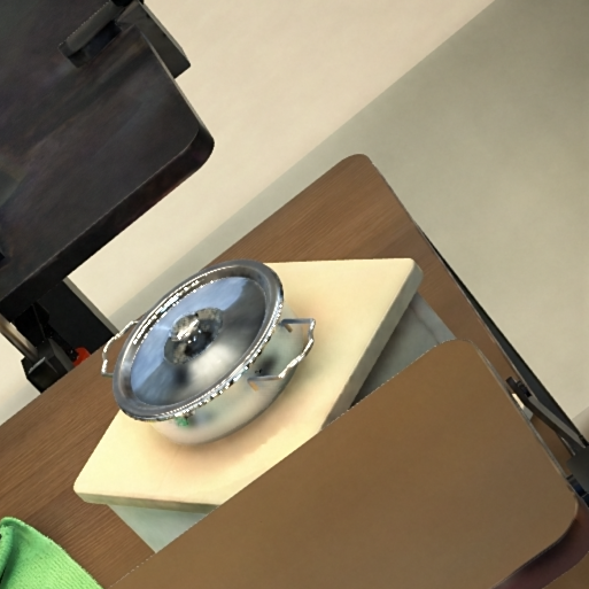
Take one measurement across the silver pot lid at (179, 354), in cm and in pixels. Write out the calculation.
Actual size ≈ 9.8 cm
Edge pixels: (124, 410), (268, 266)
Size in the image = √((268 − 124)² + (410 − 266)²) = 204 px
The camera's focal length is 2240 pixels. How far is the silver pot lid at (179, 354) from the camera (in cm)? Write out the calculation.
Distance = focal length × actual size / size in the image = 2240 × 9.8 / 204 = 107.6 cm
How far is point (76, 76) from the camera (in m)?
1.604
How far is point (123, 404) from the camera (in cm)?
108.6
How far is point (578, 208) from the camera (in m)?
2.405
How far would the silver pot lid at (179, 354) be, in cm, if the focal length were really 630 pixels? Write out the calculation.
Distance = focal length × actual size / size in the image = 630 × 9.8 / 204 = 30.3 cm
